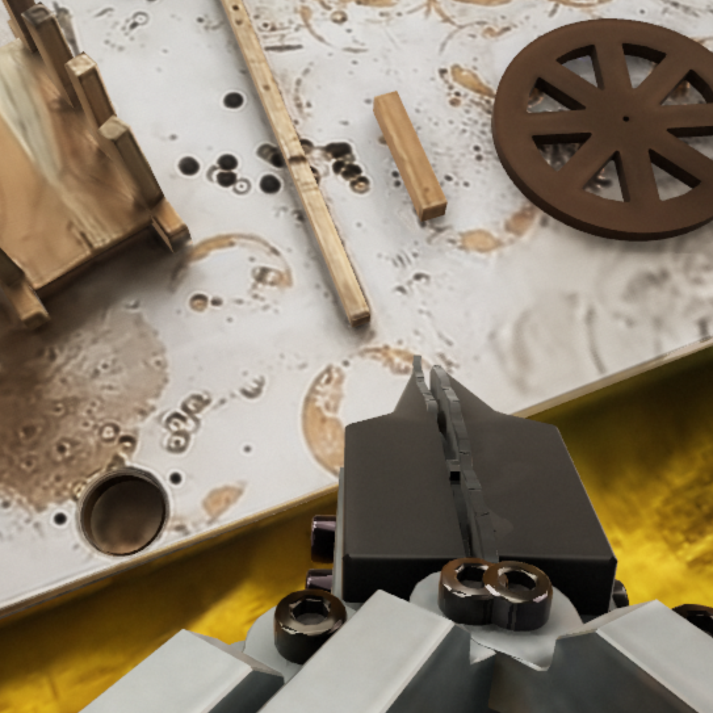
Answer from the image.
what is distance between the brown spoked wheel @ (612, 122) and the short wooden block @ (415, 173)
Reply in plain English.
The distance is about 10.3 centimetres.
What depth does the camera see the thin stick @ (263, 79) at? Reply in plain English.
Its depth is about 40.3 centimetres.
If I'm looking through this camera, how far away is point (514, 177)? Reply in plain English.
Estimated at 38.6 centimetres.
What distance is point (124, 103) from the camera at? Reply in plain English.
Roughly 40.5 centimetres.
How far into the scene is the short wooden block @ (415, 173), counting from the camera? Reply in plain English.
About 37.7 centimetres from the camera.
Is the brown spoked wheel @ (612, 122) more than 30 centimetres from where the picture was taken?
Yes
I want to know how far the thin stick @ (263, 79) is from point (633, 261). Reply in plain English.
I get 20.4 centimetres.
